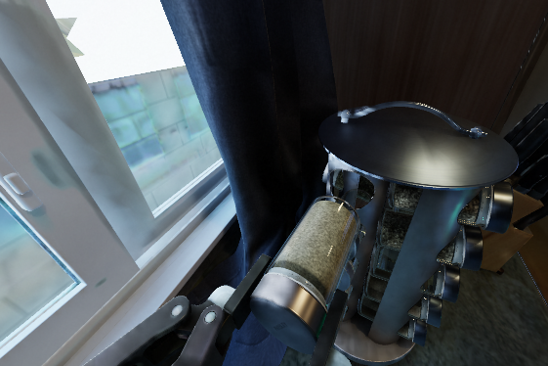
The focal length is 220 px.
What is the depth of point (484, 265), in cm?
43.8
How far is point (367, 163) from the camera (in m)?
0.176
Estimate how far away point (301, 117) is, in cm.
40.9
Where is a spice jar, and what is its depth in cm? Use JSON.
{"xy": [326, 246], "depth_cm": 13.5}
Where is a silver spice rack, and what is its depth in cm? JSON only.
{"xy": [420, 161], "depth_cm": 17.4}
